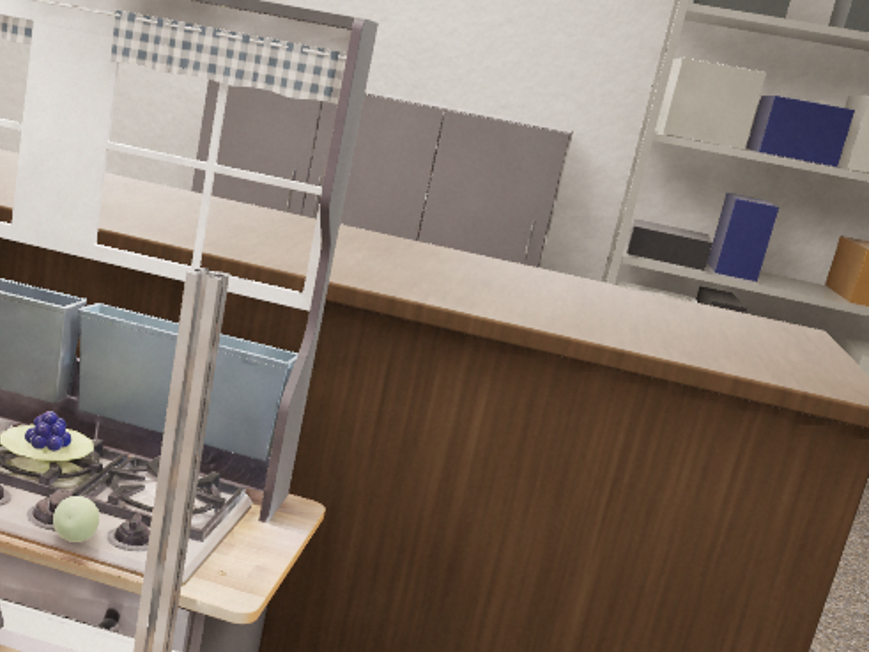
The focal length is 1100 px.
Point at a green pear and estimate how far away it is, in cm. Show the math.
Location: (85, 514)
Edge pixels: (53, 519), (99, 519)
Apparent size = 99 − 53 = 46 px
True size ≈ 4.1 cm
Distance = focal length × true size / apparent size = 1100 × 4.1 / 46 = 98.0 cm
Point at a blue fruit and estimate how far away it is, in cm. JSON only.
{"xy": [43, 436], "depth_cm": 114.8}
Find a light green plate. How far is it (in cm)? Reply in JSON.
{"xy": [80, 445], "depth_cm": 118.1}
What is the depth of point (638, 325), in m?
1.395
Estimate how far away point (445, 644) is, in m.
1.388
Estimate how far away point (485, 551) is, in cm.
134.7
